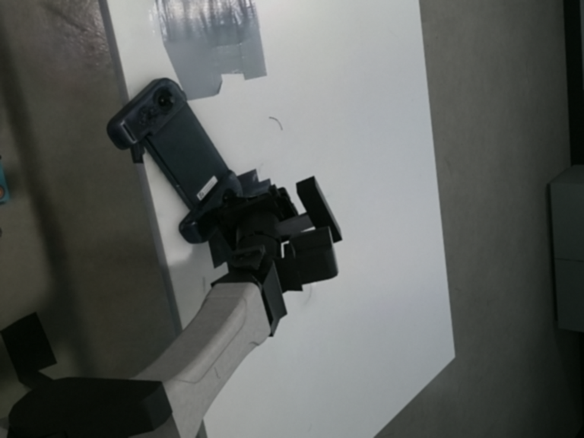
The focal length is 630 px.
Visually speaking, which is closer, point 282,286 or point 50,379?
point 282,286

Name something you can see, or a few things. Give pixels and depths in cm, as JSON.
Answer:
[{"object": "black controller", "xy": [194, 167], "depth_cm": 90.1}]

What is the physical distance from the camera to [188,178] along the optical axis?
0.894m

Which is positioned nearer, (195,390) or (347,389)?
(195,390)

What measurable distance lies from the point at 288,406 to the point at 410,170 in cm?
56.2

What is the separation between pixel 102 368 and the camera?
1.695 meters

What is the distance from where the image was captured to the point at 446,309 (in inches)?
59.97

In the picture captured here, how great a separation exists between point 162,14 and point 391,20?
22.46 inches

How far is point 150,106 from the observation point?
823mm

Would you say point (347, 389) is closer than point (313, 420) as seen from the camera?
No

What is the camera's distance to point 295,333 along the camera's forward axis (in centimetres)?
111.1

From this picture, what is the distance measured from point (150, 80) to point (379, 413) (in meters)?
0.845

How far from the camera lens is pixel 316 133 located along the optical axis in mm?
1120

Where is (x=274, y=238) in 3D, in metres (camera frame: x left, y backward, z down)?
(0.022, -0.781, 0.024)

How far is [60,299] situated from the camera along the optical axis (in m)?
1.593

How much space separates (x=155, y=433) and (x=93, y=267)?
120.7 cm

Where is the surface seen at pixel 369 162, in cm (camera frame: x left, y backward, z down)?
(-15.1, -124.5, -11.1)

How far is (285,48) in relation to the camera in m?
1.047
